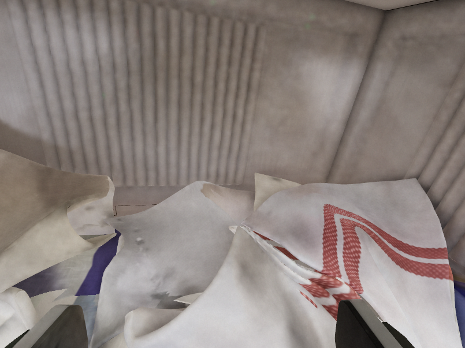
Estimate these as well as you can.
To face pixel (322, 294) head-on, the hand should translate 1.9 inches right and 0.5 inches down.
To face pixel (368, 88) head-on, the hand should translate 6.2 inches right and 4.2 inches up.
To face pixel (308, 216) head-on, the hand should translate 2.3 inches right and 0.3 inches up.
Depth-wise, along the approach, pixel (322, 294) lies in front of the fingers by 0.5 inches.
